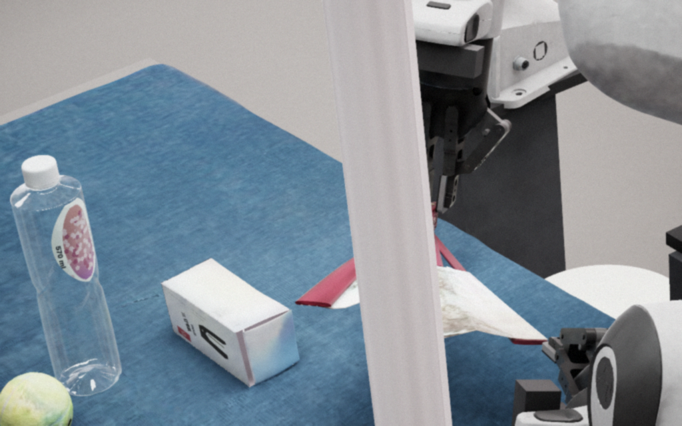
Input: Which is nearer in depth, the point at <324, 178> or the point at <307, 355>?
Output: The point at <307, 355>
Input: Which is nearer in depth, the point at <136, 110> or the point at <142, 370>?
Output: The point at <142, 370>
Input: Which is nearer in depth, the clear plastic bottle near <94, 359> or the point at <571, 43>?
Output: The point at <571, 43>
